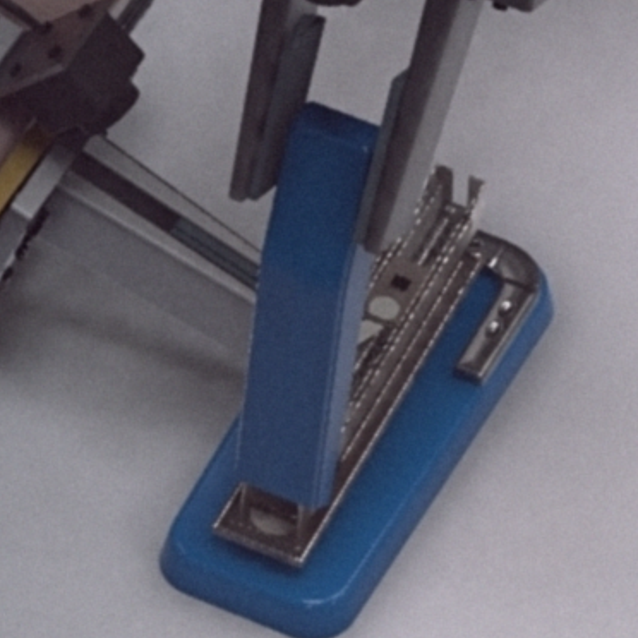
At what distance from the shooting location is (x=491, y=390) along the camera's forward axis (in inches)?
51.72

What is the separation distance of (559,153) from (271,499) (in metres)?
0.159

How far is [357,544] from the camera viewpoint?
1.275 m

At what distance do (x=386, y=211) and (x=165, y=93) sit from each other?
0.683ft

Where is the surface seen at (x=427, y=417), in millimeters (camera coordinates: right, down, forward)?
(28, 25, 1302)

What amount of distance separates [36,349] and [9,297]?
0.063 ft

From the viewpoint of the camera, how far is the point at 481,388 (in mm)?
1310

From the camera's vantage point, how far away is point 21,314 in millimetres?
1335

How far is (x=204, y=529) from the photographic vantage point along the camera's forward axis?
1.277m

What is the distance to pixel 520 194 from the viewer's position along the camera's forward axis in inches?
53.85

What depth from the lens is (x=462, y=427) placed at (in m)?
1.303

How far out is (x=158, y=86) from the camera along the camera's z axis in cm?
139.0

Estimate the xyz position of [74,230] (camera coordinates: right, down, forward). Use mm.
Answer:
(-62, -22, 1297)

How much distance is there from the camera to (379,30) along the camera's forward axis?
4.613 ft

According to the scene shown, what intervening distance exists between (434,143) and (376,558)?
12.5 centimetres

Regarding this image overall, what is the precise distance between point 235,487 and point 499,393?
0.084 meters

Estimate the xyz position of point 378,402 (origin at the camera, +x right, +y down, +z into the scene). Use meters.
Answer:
(0.015, 0.021, 1.289)
